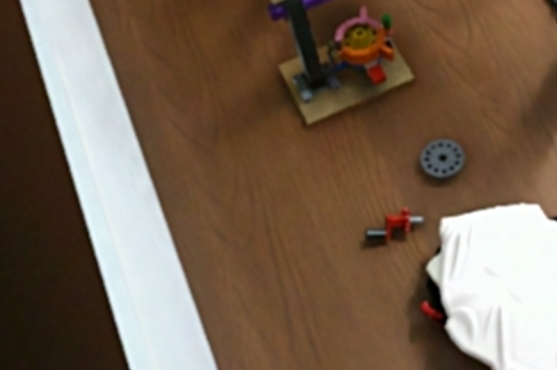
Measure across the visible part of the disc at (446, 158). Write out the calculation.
Physical size: about 6.9 cm
Opposite edges: (420, 158), (464, 158)
Size in pixels = 464 - 420 = 44 px
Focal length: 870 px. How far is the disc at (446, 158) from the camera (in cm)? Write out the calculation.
Depth = focal length * physical size / size in pixels = 870 * 6.9 / 44 = 136.4 cm
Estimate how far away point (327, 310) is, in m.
1.298
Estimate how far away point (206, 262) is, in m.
1.360
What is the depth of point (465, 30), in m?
1.523
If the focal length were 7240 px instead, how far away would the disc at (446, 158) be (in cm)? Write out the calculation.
Depth = focal length * physical size / size in pixels = 7240 * 6.9 / 44 = 1135.4 cm
